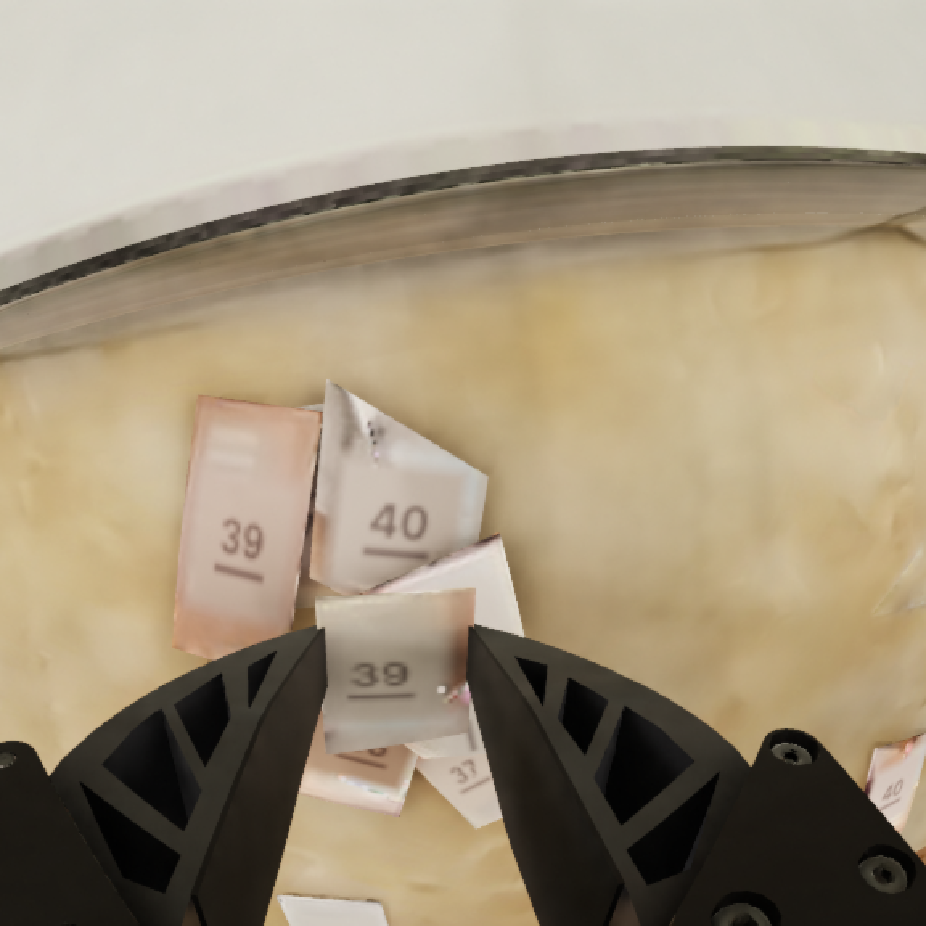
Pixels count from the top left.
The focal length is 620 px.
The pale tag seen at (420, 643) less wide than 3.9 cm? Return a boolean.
true
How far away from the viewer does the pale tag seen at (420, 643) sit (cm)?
Close to 11.1 cm.
